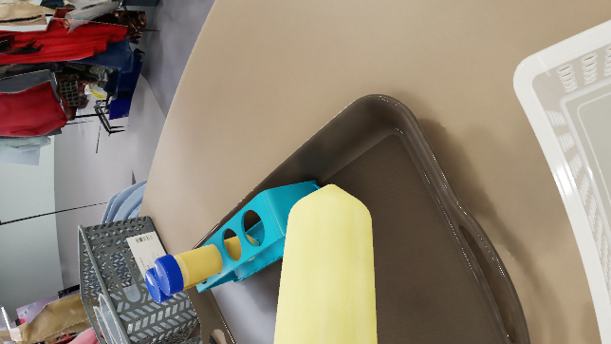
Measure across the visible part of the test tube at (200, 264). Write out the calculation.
Physical span ~ 2.7 cm
Edge pixels: (194, 248), (205, 278)
Apparent span = sqrt((205 - 194)**2 + (278 - 248)**2) = 32 px
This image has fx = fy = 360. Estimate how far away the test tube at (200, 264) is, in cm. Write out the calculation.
Distance = focal length * physical span / apparent span = 360 * 2.7 / 32 = 30.4 cm
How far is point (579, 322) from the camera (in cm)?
19.6
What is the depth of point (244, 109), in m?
0.337
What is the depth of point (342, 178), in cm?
27.8
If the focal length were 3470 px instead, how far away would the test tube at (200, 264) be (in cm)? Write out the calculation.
Distance = focal length * physical span / apparent span = 3470 * 2.7 / 32 = 292.8 cm
